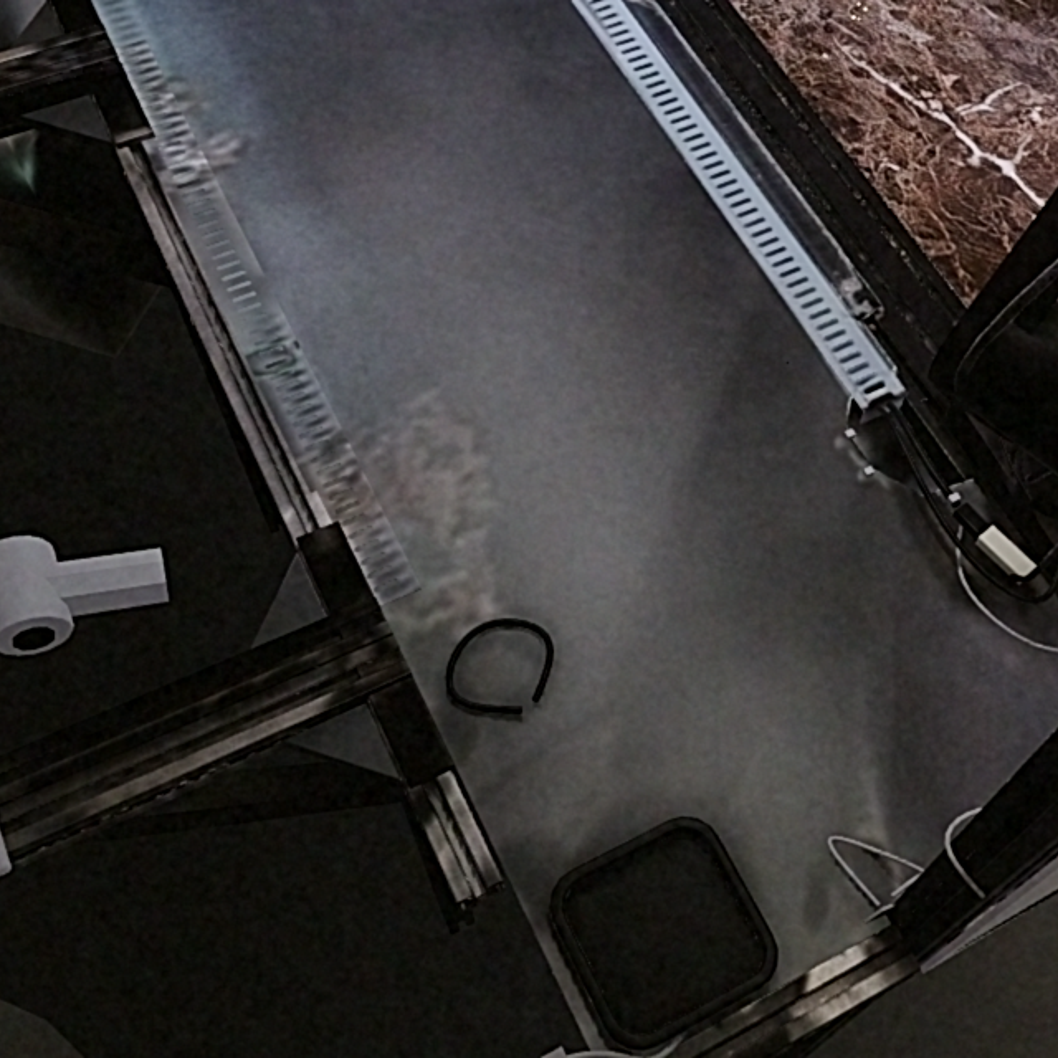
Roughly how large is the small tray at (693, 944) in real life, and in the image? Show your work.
True size: about 11.0 cm
Edges: (620, 845), (707, 1019)
Size in the image = sqrt((707 - 620)^2 + (1019 - 845)^2) = 195 px
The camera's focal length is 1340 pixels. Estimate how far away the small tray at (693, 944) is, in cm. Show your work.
Distance from the camera = focal length * true size / size in the image = 1340 * 11.0 / 195 = 75.6 cm
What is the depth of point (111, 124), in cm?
104.1
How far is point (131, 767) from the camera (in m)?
0.801
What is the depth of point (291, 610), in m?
0.861
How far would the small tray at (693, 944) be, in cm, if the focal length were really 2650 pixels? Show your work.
Distance from the camera = focal length * true size / size in the image = 2650 * 11.0 / 195 = 149.5 cm
